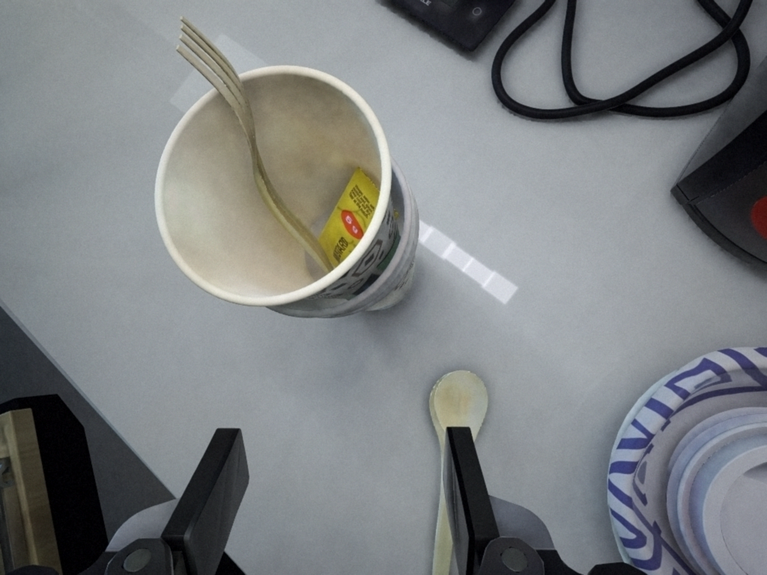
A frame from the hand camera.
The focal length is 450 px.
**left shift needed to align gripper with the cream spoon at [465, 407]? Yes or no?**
no

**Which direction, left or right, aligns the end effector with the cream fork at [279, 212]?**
left

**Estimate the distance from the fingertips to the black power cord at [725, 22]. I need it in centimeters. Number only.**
36.4

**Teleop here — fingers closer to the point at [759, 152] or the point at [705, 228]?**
point at [759, 152]

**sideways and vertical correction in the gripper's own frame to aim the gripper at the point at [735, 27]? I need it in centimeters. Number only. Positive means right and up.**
23.6, 14.2

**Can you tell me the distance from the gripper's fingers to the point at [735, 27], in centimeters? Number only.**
35.0

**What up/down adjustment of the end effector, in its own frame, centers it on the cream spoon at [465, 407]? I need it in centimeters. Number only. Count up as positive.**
-9.1

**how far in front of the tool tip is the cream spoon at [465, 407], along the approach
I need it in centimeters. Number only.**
13.5

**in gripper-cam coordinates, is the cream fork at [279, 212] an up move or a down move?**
up

